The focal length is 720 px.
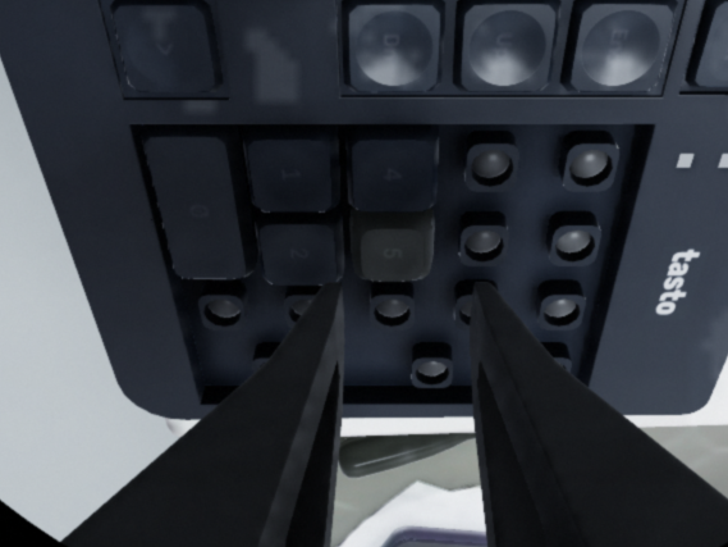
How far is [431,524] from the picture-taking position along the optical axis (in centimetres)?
49.4

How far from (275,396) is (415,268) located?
6.5 centimetres

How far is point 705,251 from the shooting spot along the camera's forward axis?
0.149 meters

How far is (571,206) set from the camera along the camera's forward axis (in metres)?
0.151

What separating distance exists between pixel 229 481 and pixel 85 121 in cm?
8.5

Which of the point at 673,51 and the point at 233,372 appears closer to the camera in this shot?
the point at 673,51

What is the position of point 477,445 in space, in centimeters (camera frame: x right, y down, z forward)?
(2.0, 3.1, 12.9)

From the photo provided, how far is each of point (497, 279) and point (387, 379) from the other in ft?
0.138

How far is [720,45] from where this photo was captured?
4.74 inches

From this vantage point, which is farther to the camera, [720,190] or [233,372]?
[233,372]

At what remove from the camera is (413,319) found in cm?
16.5

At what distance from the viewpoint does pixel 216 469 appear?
0.078 m

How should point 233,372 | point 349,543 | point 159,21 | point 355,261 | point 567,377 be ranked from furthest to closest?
point 349,543 → point 233,372 → point 355,261 → point 159,21 → point 567,377

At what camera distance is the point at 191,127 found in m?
0.135

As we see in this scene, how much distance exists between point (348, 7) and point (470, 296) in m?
0.070

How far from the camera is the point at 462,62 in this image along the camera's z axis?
12.3 centimetres

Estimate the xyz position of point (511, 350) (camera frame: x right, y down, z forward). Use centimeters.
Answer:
(2.1, 1.1, 10.4)
